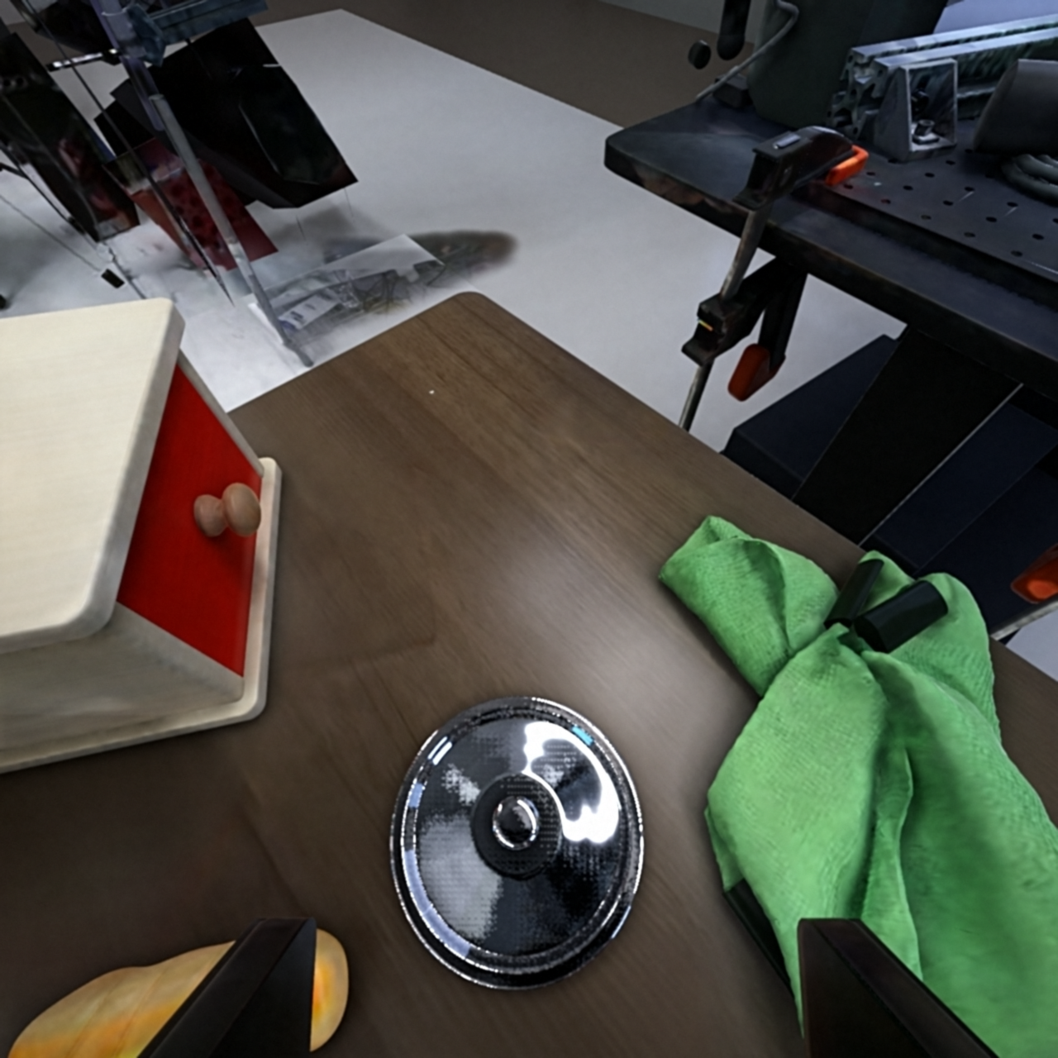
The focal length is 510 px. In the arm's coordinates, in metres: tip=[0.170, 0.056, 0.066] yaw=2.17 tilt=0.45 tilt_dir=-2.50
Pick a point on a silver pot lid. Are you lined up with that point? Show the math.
Silver pot lid: pixel (529, 814)
Going straight down, the gripper lands at: (547, 897)
Offset right in the image: about -0.006 m
Offset up in the image: about 0.026 m
Image right, in the arm's axes = (cos(yaw), sin(yaw)) = (cos(2.17), sin(2.17)) = (-0.564, 0.826)
Image up, in the arm's axes = (-sin(yaw), cos(yaw)) = (-0.826, -0.564)
Move = offset right * image right + offset up * image up = -0.006 * (-0.564, 0.826) + 0.026 * (-0.826, -0.564) = (-0.018, -0.020) m
Target = tip + move = (0.170, 0.056) + (-0.018, -0.020) = (0.152, 0.036) m
Distance to move = sqrt((-0.018)^2 + (-0.020)^2) = 0.027 m
Lined up (within 0.02 m)? 0.027 >= 0.02, so no
